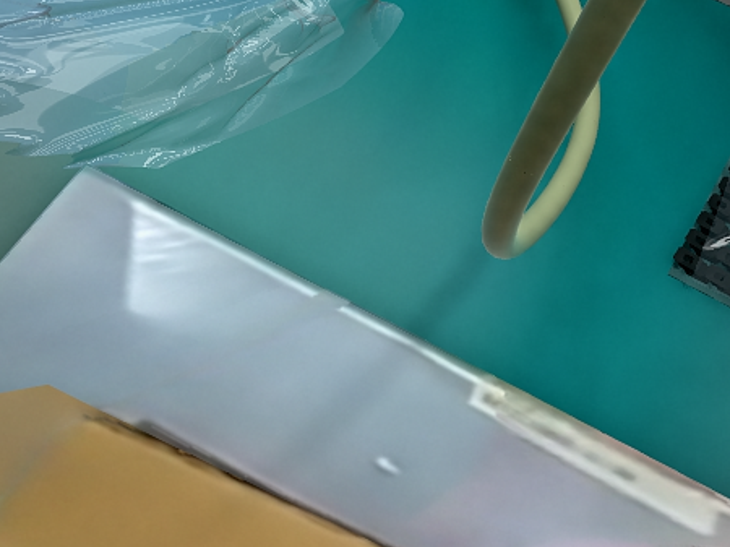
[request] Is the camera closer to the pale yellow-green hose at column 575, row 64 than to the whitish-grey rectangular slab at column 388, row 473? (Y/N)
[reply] Y
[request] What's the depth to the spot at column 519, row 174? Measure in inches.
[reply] 10.4
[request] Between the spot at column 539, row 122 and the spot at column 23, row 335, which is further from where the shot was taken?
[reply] spot at column 23, row 335
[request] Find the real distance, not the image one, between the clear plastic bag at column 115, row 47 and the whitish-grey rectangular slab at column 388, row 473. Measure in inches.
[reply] 7.6
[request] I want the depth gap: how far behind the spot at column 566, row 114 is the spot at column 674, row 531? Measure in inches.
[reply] 6.6
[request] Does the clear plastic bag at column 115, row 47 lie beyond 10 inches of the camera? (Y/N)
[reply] Y
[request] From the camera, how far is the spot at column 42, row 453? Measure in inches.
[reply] 15.5
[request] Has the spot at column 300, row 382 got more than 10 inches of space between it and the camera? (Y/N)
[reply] Y
